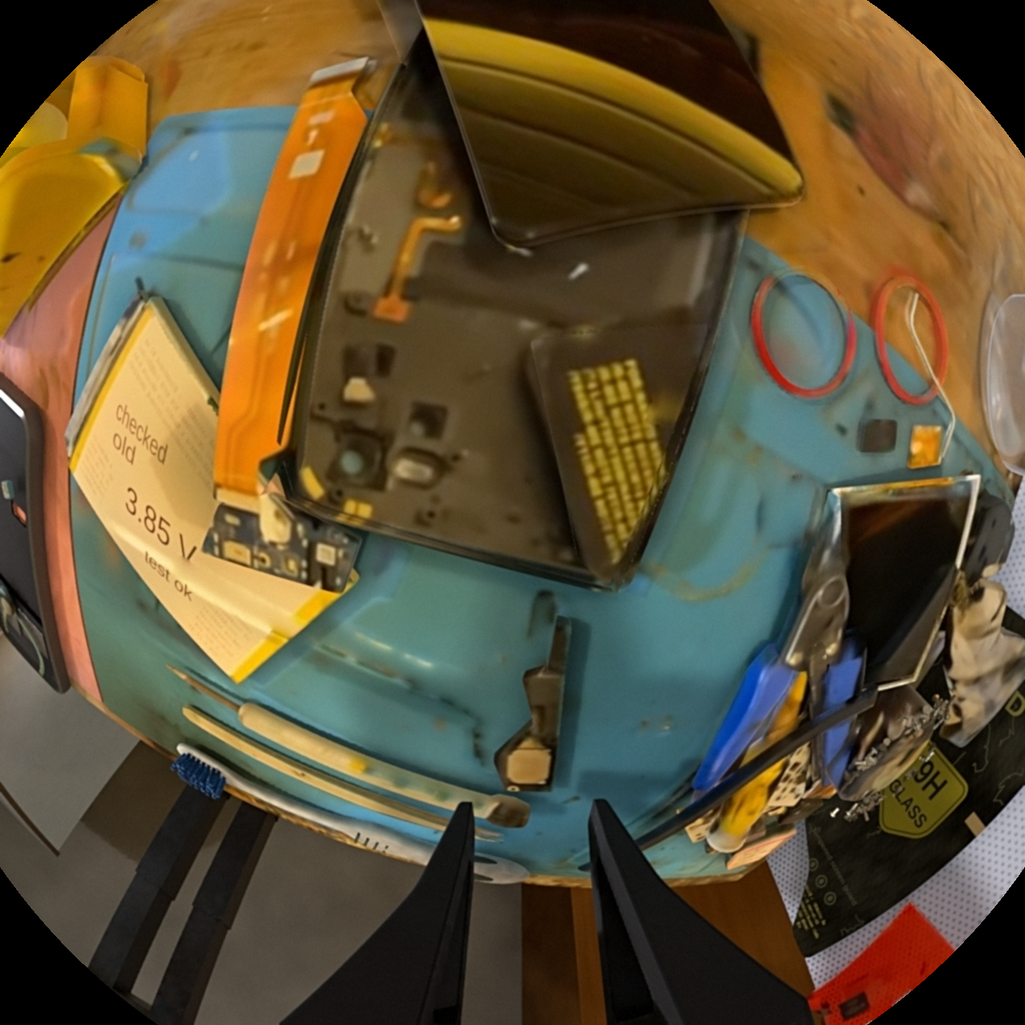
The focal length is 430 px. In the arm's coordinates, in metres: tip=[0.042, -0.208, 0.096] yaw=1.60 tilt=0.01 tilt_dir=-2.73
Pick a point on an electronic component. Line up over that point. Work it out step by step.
Electronic component: at (512, 760)
Where the gripper would land: (530, 761)
Gap right in the image ≈ -0.006 m
Gap up in the image ≈ 0.000 m
Image right, in the arm's axes = (cos(yaw), sin(yaw)) = (cos(1.60), sin(1.60)) = (-0.029, 1.000)
Image up, in the arm's axes = (-sin(yaw), cos(yaw)) = (-1.000, -0.029)
Move = gap right × image right + gap up × image up = -0.006 × (-0.029, 1.000) + 0.000 × (-1.000, -0.029) = (0.000, -0.006) m
Goal = tip + move = (0.042, -0.208) + (0.000, -0.006) = (0.042, -0.214) m
Distance to move = √(0.000² + (-0.006)²) = 0.006 m
Lined up already (within 0.02 m)? 0.006 < 0.02, so yes
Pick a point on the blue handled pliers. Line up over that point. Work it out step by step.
Blue handled pliers: at (825, 603)
Where the gripper would land: (530, 761)
Gap right in the image ≈ 0.075 m
Gap up in the image ≈ 0.055 m
Image right, in the arm's axes = (cos(yaw), sin(yaw)) = (cos(1.60), sin(1.60)) = (-0.029, 1.000)
Image up, in the arm's axes = (-sin(yaw), cos(yaw)) = (-1.000, -0.029)
Move = gap right × image right + gap up × image up = 0.075 × (-0.029, 1.000) + 0.055 × (-1.000, -0.029) = (-0.057, 0.073) m
Goal = tip + move = (0.042, -0.208) + (-0.057, 0.073) = (-0.015, -0.135) m
Distance to move = √((-0.057)² + 0.073²) = 0.093 m
Lined up already (within 0.02 m)? 0.093 ≥ 0.02, so no
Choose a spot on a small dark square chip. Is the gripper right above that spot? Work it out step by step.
Small dark square chip: at (883, 439)
Where the gripper would land: (530, 761)
Gap right in the image ≈ 0.093 m
Gap up in the image ≈ 0.096 m
Image right, in the arm's axes = (cos(yaw), sin(yaw)) = (cos(1.60), sin(1.60)) = (-0.029, 1.000)
Image up, in the arm's axes = (-sin(yaw), cos(yaw)) = (-1.000, -0.029)
Move = gap right × image right + gap up × image up = 0.093 × (-0.029, 1.000) + 0.096 × (-1.000, -0.029) = (-0.099, 0.090) m
Goal = tip + move = (0.042, -0.208) + (-0.099, 0.090) = (-0.057, -0.118) m
Distance to move = √((-0.099)² + 0.090²) = 0.134 m
Lined up (within 0.02 m)? 0.134 ≥ 0.02, so no
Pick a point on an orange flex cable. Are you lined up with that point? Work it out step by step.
Orange flex cable: at (289, 251)
Where the gripper would land: (530, 761)
Gap right in the image ≈ -0.051 m
Gap up in the image ≈ 0.135 m
Image right, in the arm's axes = (cos(yaw), sin(yaw)) = (cos(1.60), sin(1.60)) = (-0.029, 1.000)
Image up, in the arm's axes = (-sin(yaw), cos(yaw)) = (-1.000, -0.029)
Move = gap right × image right + gap up × image up = -0.051 × (-0.029, 1.000) + 0.135 × (-1.000, -0.029) = (-0.134, -0.055) m
Goal = tip + move = (0.042, -0.208) + (-0.134, -0.055) = (-0.092, -0.263) m
Distance to move = √((-0.134)² + (-0.055)²) = 0.145 m
Lined up (within 0.02 m)? 0.145 ≥ 0.02, so no
